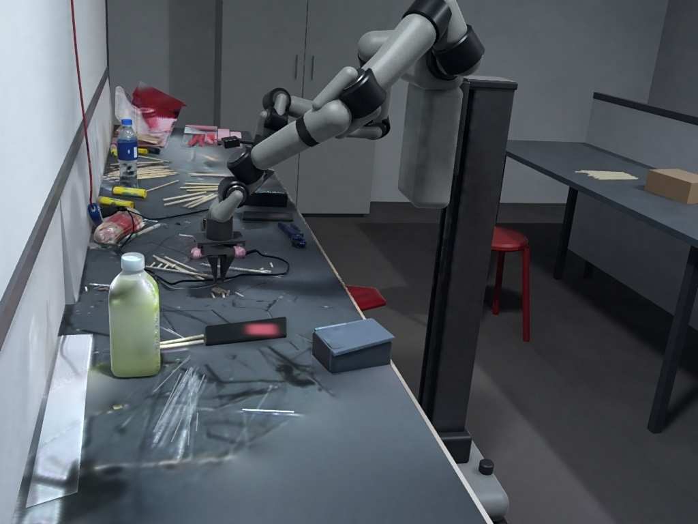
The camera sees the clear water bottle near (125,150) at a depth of 2.29m.
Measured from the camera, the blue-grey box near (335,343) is 1.34m away.
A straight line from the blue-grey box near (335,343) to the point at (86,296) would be 0.58m long.
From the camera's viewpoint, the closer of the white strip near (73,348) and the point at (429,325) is the white strip near (73,348).
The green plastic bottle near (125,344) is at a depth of 1.24m.
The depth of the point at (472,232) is 1.86m.
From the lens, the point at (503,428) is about 2.64m away.
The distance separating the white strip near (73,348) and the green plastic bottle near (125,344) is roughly 0.16m.
